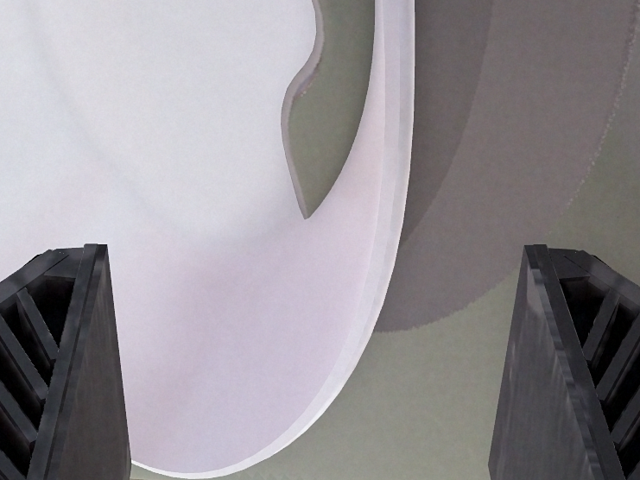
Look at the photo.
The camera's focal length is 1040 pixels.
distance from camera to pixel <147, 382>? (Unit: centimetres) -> It's 20.8 cm away.
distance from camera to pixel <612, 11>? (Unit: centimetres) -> It's 11.8 cm away.
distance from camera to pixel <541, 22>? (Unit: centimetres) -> It's 12.4 cm away.
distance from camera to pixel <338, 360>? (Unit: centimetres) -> It's 13.6 cm away.
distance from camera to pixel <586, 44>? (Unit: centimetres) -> It's 12.1 cm away.
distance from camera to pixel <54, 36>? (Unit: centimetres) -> It's 20.9 cm away.
